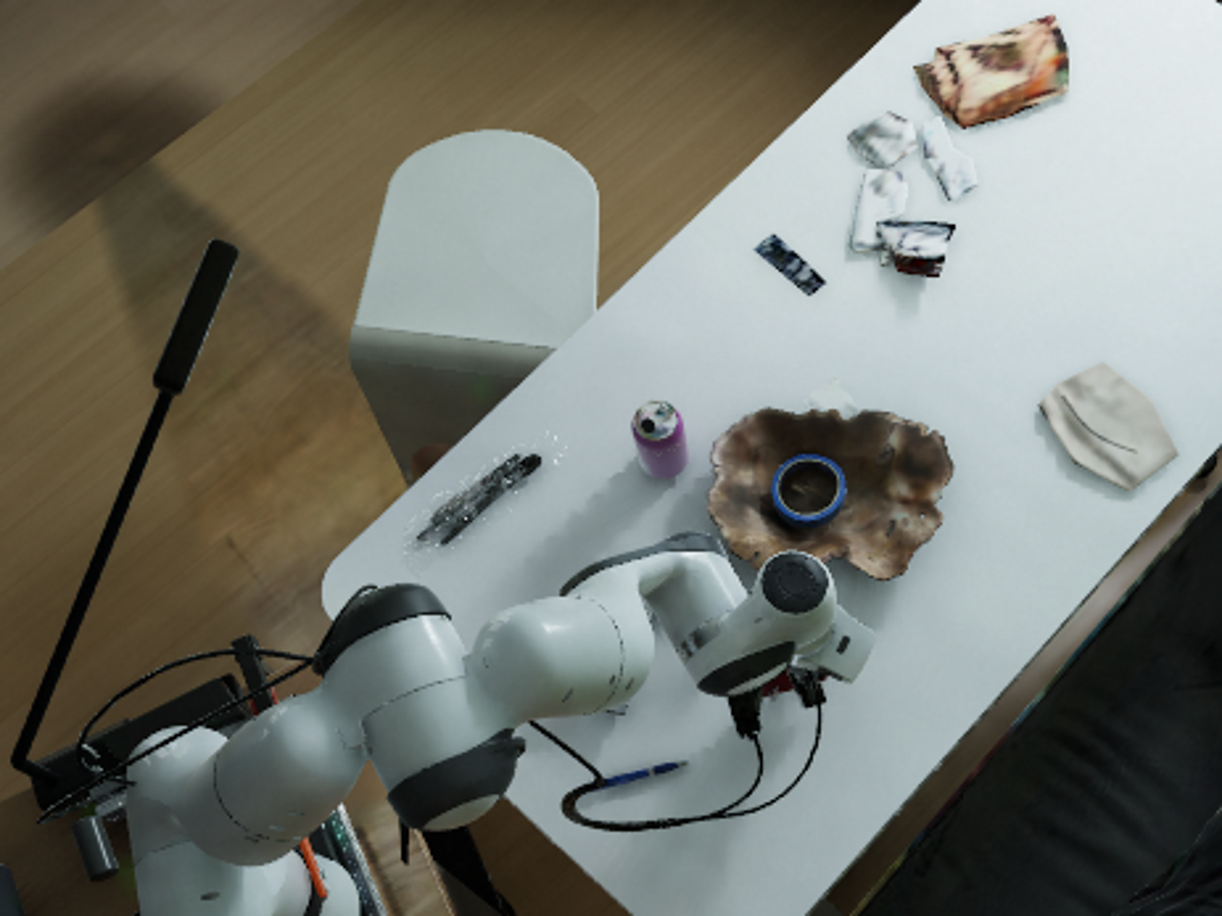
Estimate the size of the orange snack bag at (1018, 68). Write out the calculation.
Actual size ≈ 21.5 cm
Edges: (929, 95), (1068, 54)
Size in pixels = √((1068 − 929)² + (95 − 54)²) = 145 px
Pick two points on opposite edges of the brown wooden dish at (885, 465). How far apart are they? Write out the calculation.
Actual size ≈ 28.3 cm
Edges: (715, 480), (936, 499)
Size in pixels = √((936 − 715)² + (499 − 480)²) = 222 px
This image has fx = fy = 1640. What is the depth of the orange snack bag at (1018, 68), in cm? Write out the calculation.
Distance = focal length × actual size / size in pixels = 1640 × 21.5 / 145 = 243.2 cm
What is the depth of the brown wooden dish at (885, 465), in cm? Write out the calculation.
Distance = focal length × actual size / size in pixels = 1640 × 28.3 / 222 = 209.1 cm
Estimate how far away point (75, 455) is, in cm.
297.2
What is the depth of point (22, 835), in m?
1.980
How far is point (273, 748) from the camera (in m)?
1.360
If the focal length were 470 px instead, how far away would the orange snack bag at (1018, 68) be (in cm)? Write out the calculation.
Distance = focal length × actual size / size in pixels = 470 × 21.5 / 145 = 69.7 cm
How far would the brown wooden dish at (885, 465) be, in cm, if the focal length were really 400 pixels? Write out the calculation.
Distance = focal length × actual size / size in pixels = 400 × 28.3 / 222 = 51.0 cm
